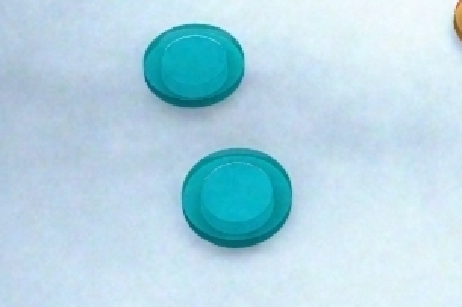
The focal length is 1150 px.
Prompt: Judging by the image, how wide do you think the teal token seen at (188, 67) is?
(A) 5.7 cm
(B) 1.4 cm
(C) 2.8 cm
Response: (C) 2.8 cm

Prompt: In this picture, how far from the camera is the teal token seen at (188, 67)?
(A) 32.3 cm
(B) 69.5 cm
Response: (A) 32.3 cm

